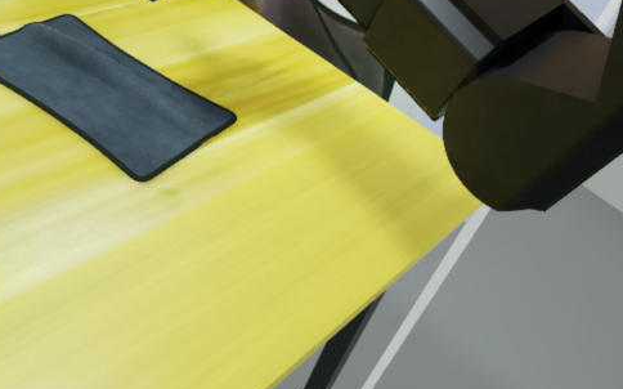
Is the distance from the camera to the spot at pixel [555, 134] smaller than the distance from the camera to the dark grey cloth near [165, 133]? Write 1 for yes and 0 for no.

1

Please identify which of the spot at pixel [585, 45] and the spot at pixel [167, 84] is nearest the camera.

the spot at pixel [585, 45]

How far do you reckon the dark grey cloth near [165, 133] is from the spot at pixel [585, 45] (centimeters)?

40.3 cm

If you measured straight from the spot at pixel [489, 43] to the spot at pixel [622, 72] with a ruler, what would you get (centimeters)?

8.4 cm

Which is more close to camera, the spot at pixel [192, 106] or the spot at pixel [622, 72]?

the spot at pixel [622, 72]

